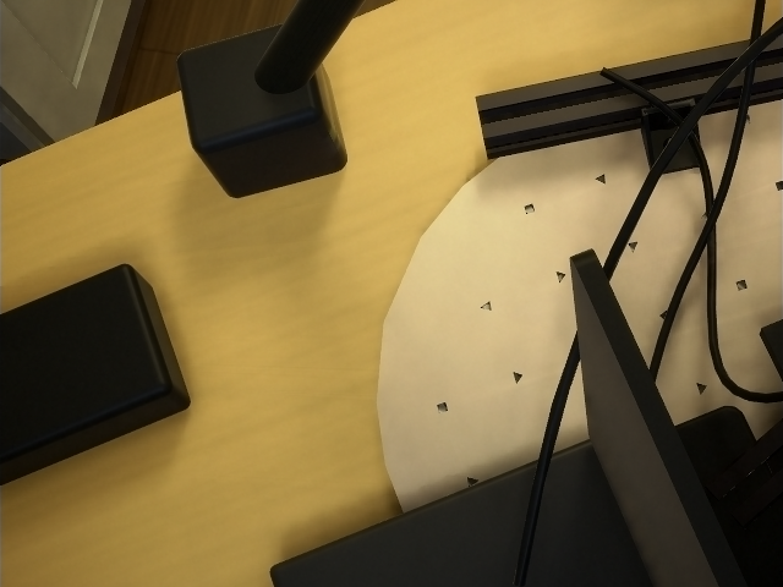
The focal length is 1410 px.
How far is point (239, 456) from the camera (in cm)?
72.0
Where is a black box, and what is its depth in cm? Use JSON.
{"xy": [82, 332], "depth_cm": 70.7}
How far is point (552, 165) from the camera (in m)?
0.729
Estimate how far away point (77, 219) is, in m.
0.774
